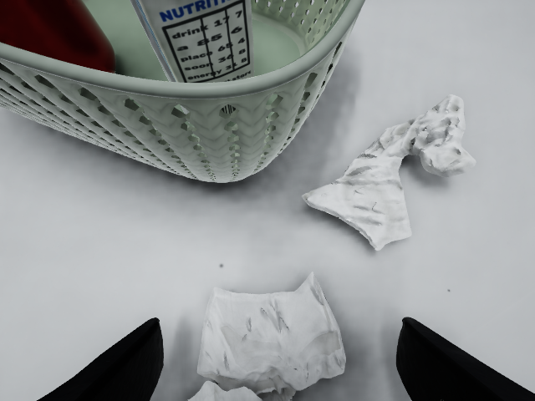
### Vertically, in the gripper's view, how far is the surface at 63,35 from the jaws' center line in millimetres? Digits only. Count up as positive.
129

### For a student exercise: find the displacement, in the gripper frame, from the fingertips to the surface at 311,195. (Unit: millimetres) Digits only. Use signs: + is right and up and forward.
(16, 56, 31)

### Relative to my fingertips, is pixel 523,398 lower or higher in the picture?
lower

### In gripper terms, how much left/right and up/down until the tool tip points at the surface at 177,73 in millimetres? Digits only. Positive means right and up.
(-44, 109)

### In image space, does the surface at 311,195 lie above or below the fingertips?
above

